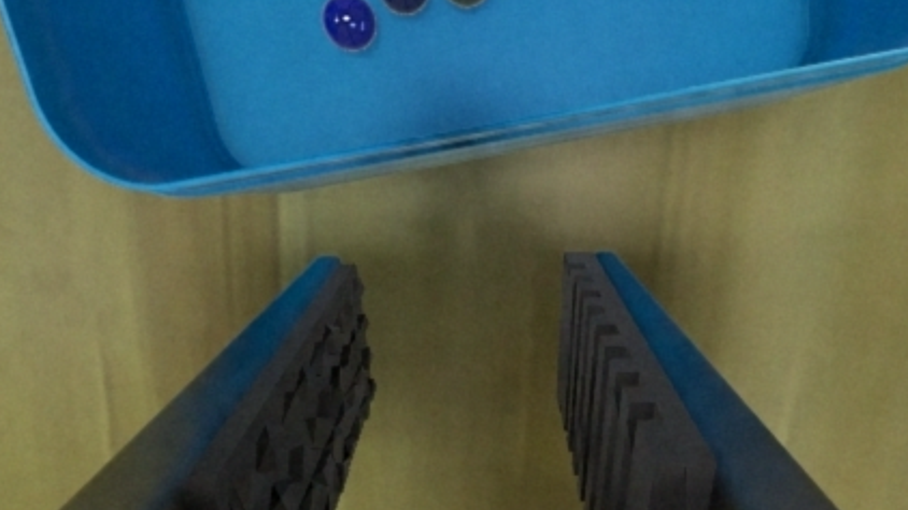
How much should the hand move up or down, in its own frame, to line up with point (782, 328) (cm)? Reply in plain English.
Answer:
In the gripper's frame, the vertical correction needed to align with point (782, 328) is 4.8 centimeters down.
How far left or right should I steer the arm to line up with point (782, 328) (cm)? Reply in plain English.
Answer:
I need to move sideways to line up with point (782, 328), and the move is 10.5 centimeters to the right.
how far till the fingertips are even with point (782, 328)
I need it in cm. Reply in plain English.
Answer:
Ignoring sideways offset, point (782, 328) is ahead of the fingertips along the gripper's axis by 8.1 centimeters.
